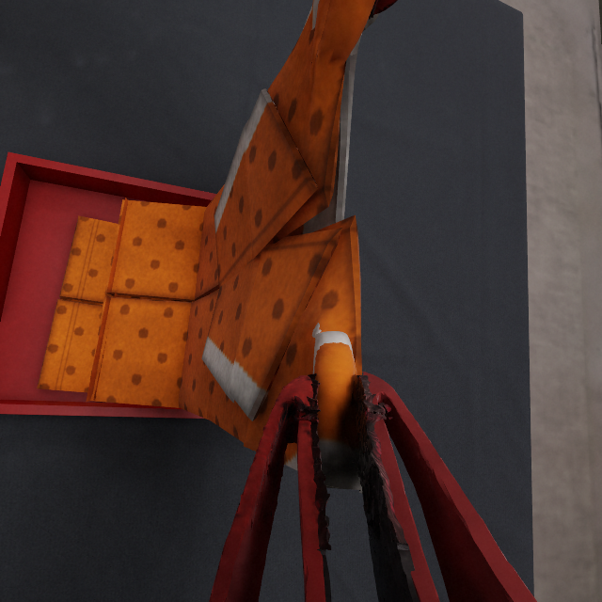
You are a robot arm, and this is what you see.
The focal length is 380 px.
(1) camera to the surface at (410, 257) longer than camera to the surface at (310, 171)? True or false?
Solution: true
(2) Estimate the distance from the camera to the surface at (267, 520).
Solution: ~69 millimeters
(3) How far is the surface at (494, 198) from me, looking through this camera?
Solution: ~572 millimeters
(4) How far would I have to move to get from the surface at (461, 260) to the surface at (267, 520) in a straight line?
Solution: ~529 millimeters
(5) distance from camera to the surface at (534, 420)?
Solution: ~1663 millimeters
(6) Verify: the surface at (13, 70) has smaller depth from the camera than the surface at (461, 260). True or false?
Solution: true
(7) How far is it from the surface at (310, 171) over to the surface at (494, 198)?
Solution: ~530 millimeters
